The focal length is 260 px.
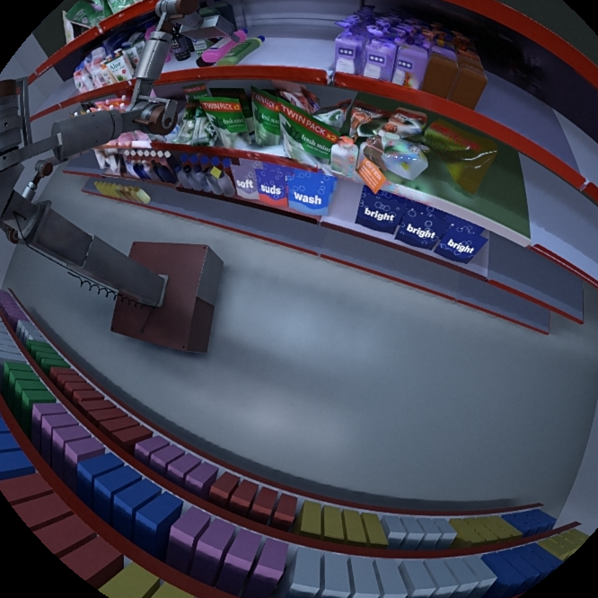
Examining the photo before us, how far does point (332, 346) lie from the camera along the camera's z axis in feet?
4.793

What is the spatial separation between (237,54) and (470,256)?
1236 mm

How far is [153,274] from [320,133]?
103.0 centimetres

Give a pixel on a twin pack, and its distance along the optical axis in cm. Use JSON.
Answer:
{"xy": [270, 132], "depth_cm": 81.4}

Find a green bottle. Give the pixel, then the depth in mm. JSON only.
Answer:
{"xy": [247, 46], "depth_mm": 557}

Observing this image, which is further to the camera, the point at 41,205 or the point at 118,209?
the point at 118,209

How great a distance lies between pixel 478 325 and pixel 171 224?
90.10 inches

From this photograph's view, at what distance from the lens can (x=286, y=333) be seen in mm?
1500

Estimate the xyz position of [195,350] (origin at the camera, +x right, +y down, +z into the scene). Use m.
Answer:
(-0.556, 0.281, 1.301)

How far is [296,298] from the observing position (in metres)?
1.543

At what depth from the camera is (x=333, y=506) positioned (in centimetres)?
86.0

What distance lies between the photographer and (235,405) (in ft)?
4.679

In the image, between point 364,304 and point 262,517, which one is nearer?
point 262,517

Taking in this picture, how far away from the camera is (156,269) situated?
4.355 ft

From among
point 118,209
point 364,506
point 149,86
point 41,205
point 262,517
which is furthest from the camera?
point 118,209

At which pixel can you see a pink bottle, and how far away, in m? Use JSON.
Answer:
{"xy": [224, 45], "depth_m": 0.525}

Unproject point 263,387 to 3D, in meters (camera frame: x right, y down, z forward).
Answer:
(-0.208, 0.513, 1.439)

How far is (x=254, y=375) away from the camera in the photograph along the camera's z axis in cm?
145.9

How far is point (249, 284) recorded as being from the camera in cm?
159.0

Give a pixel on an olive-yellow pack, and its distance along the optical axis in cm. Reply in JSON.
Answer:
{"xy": [468, 162], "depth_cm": 67.3}

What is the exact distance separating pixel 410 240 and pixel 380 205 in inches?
8.67
